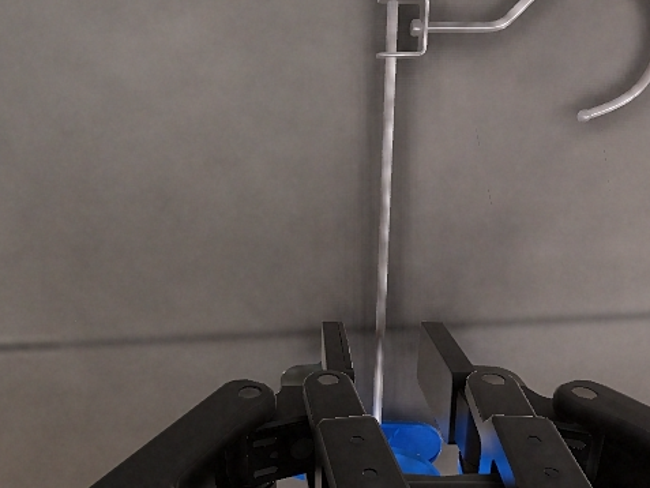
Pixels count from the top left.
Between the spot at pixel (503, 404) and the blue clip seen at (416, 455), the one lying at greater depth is the blue clip seen at (416, 455).
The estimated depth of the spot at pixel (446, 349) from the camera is 0.144 m.
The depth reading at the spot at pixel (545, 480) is 0.081 m.
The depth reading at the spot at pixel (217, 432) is 0.098 m.
